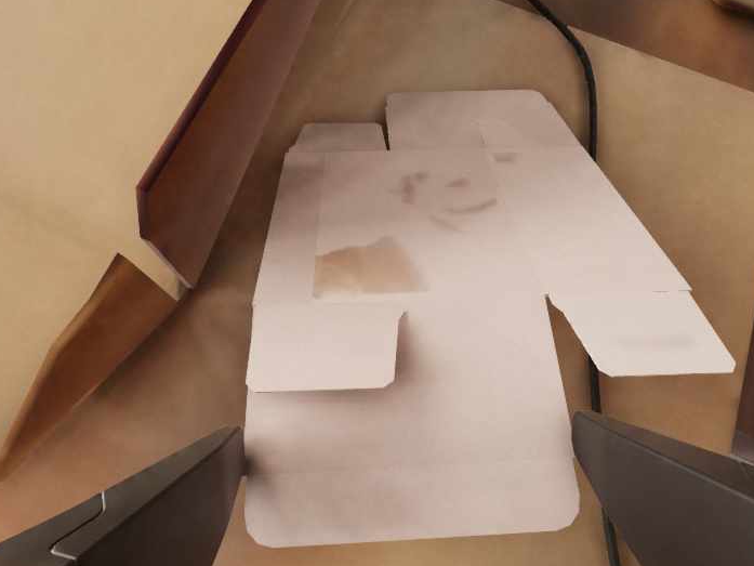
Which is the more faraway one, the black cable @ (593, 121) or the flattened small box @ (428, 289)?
black cable
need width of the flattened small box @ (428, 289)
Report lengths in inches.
4.8
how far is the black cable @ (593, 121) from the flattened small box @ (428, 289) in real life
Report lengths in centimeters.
14.8
